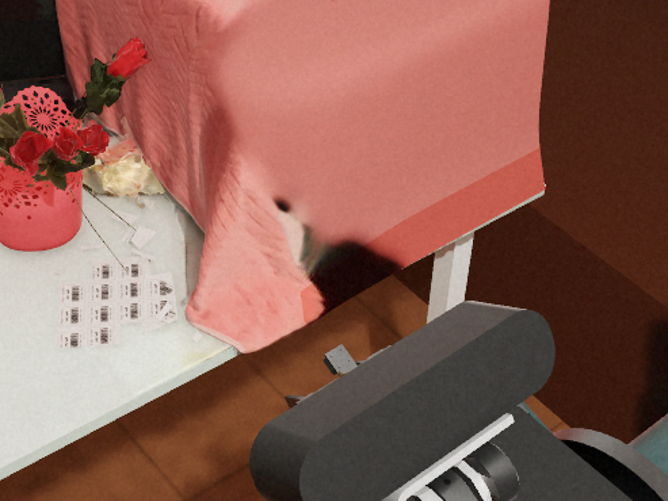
range to the white barcode label sheet at column 103, row 297 - 1.67 m
range to the red artificial flower at column 115, row 79 - 1.65 m
range to point column 447, row 203 - 1.76 m
range to point column 332, row 8 - 1.61 m
range to point column 202, row 306 - 1.64 m
range to point column 26, row 54 - 1.95 m
